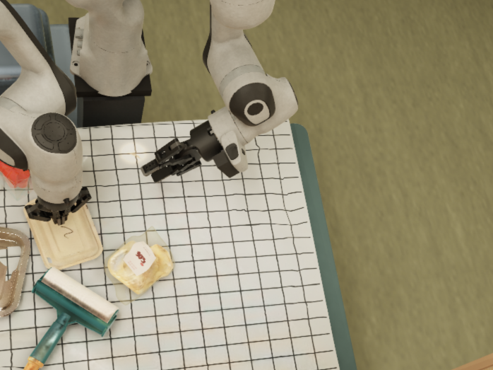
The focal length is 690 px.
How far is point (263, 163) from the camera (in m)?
1.626
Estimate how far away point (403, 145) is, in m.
2.655
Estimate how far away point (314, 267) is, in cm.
155.9
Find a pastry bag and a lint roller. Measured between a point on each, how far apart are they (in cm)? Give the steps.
Pastry bag: at (147, 251), depth ≈ 142.9 cm
Lint roller: at (92, 313), depth ≈ 135.8 cm
Gap across the image ≈ 15.6 cm
Depth gap = 142.9 - 135.8 = 7.1 cm
Distance = √(gap across the image² + depth gap²) = √(15.6² + 7.1²) = 17.1 cm
